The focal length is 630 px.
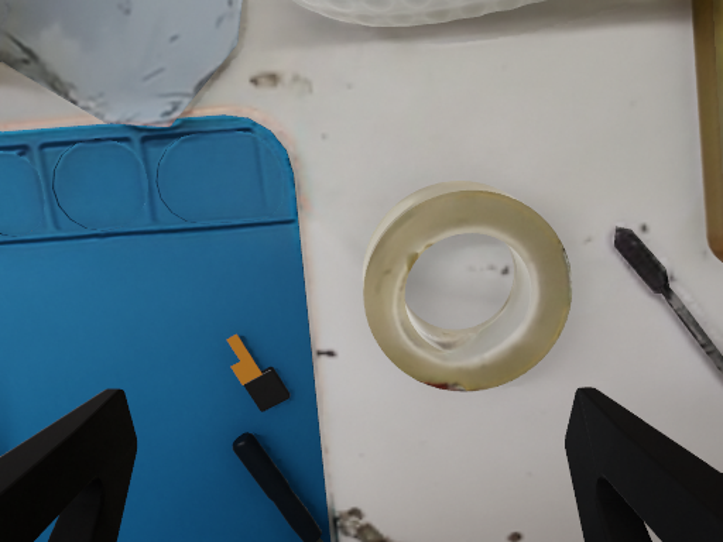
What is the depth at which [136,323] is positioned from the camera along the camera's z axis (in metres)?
0.211

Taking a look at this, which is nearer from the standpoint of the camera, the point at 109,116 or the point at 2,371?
the point at 109,116

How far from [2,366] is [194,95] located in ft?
0.378

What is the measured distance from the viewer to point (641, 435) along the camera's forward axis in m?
0.087

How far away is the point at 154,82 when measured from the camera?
0.628 ft

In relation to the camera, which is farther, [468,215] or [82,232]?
[82,232]

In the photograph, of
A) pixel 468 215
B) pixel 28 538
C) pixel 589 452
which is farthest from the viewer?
pixel 468 215

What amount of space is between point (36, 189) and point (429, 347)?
5.32 inches

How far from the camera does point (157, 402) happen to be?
219 mm

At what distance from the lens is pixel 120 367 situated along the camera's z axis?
0.707 ft

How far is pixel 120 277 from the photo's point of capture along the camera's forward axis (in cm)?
20.7

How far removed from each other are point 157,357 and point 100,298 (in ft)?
0.090

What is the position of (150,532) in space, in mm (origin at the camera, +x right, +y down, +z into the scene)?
(-78, 97, 232)

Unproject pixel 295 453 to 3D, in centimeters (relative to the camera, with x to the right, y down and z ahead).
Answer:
(-2.3, 6.5, 22.4)

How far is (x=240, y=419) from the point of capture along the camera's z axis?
0.220 m

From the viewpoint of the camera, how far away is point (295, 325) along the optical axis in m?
0.212

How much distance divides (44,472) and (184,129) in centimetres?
13.5
